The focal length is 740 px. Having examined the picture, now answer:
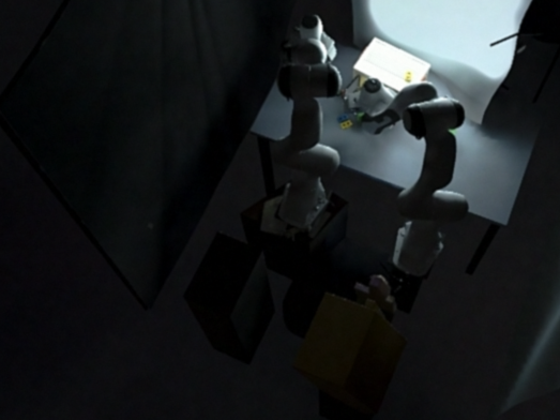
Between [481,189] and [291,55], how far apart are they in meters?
0.996

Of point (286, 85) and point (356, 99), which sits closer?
point (286, 85)

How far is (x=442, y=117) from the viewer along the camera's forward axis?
2.488 m

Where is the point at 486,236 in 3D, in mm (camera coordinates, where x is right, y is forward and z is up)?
(909, 3229, -115)

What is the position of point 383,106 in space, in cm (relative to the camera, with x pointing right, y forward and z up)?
(40.3, 285.7, 40.1)

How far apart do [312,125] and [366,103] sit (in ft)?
1.565

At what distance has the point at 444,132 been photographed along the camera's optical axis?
2.478m

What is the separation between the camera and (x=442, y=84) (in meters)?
3.271

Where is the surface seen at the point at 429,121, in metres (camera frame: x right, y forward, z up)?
(0.505, 2.479, 0.298)

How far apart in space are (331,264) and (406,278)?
43.5 cm

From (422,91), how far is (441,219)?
45.5 cm

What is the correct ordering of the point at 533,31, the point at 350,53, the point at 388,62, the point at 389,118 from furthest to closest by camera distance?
the point at 350,53
the point at 388,62
the point at 533,31
the point at 389,118

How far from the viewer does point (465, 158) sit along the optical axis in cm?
311.8

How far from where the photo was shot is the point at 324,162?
2.698 metres

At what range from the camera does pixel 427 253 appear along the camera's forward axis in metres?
2.848

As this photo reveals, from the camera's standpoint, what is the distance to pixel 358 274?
3479 mm

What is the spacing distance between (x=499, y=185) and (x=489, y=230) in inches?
8.74

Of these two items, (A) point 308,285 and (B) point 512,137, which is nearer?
(B) point 512,137

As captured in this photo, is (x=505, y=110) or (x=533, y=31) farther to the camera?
(x=505, y=110)

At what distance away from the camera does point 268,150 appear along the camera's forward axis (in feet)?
11.305

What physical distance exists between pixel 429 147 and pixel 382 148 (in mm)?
671

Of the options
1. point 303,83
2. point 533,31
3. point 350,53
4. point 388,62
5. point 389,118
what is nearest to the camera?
point 303,83

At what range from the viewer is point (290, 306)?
3.430 metres
